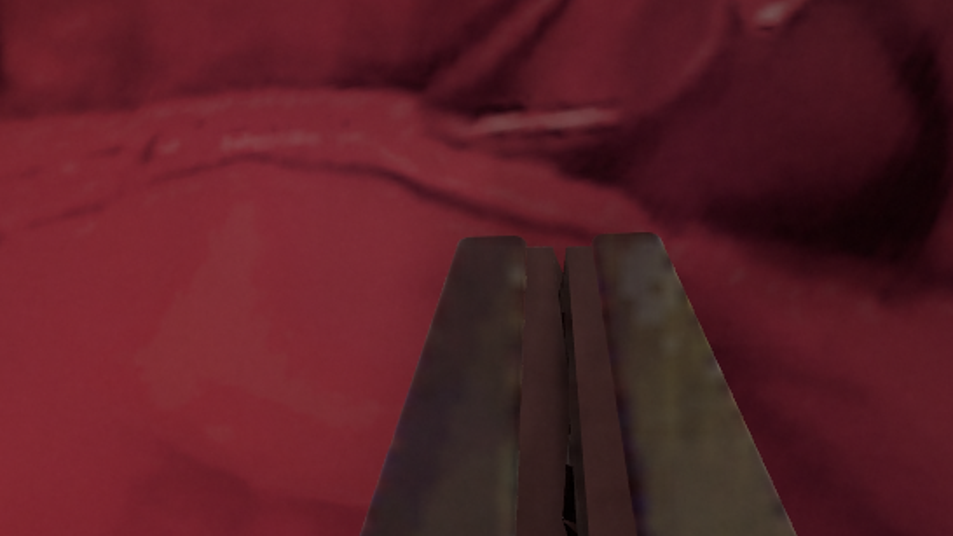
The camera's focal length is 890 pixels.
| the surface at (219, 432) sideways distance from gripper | 3.8 cm to the left |
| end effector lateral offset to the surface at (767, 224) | 2.3 cm to the right |
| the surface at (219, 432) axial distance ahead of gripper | 2.1 cm |
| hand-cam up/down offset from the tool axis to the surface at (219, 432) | 2.1 cm down |
